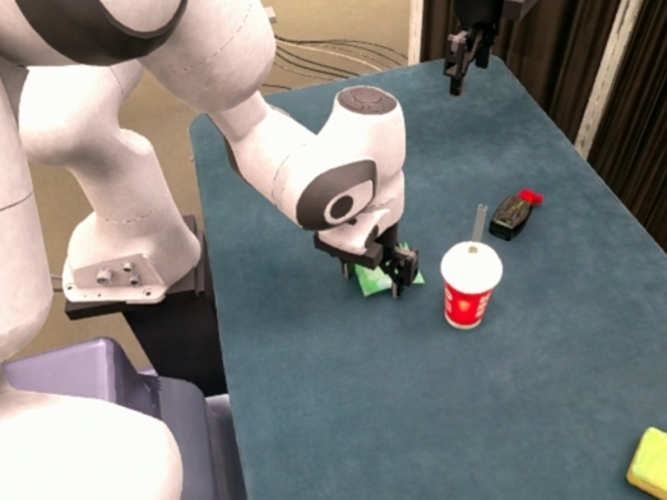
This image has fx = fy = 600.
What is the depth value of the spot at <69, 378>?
about 827 millimeters

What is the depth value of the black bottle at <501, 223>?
about 962 millimeters

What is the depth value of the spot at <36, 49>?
about 327 millimeters

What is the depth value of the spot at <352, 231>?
about 746 millimeters

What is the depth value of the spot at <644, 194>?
about 1502 millimeters

